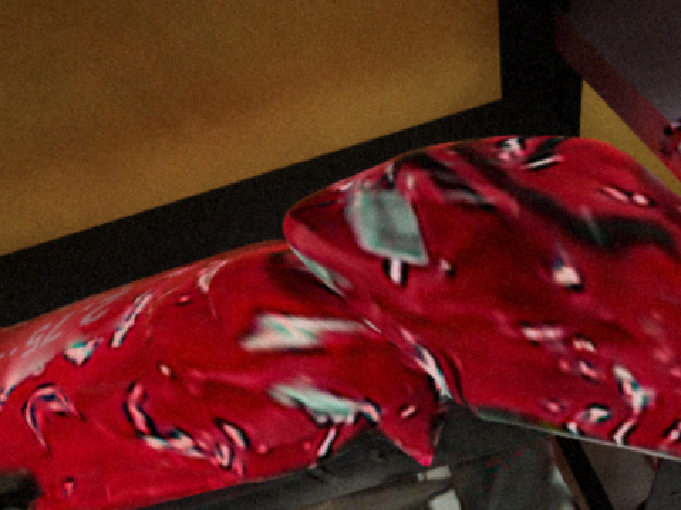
the spot at x=270, y=335 z-depth:
32cm.
d(the spot at x=304, y=264, the spot at x=562, y=97):
34cm.
sensor-to-spot at x=346, y=283 distance:
31cm.
